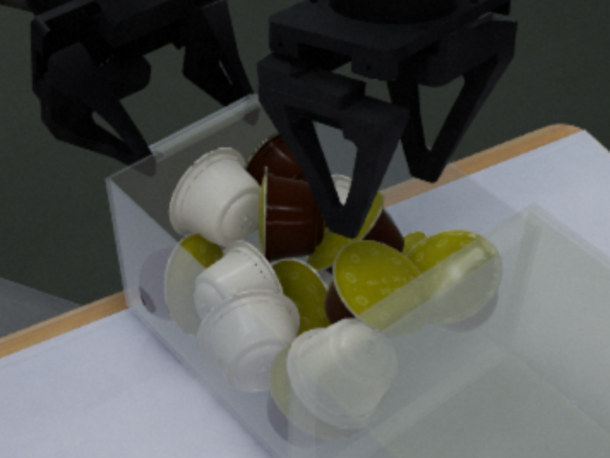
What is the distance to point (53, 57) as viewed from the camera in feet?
2.089

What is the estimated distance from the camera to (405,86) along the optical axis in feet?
1.922

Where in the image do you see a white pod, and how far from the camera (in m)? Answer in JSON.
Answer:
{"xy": [232, 215], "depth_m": 0.637}

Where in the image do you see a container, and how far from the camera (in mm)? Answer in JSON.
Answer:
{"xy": [261, 364], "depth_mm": 562}

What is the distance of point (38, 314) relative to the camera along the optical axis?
1.189 meters

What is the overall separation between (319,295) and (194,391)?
87mm

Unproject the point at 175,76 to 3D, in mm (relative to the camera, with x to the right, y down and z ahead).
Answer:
(-195, -227, 1778)

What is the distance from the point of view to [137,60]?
70.8 cm

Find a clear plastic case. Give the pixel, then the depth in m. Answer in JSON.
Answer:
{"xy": [463, 403], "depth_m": 0.504}

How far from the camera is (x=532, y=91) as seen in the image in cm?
177.2

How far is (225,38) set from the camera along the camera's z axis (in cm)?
67.8

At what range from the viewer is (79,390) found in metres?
0.637

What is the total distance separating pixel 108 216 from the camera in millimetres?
1570

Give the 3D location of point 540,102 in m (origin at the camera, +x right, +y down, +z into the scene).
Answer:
(0.341, -0.184, 1.756)
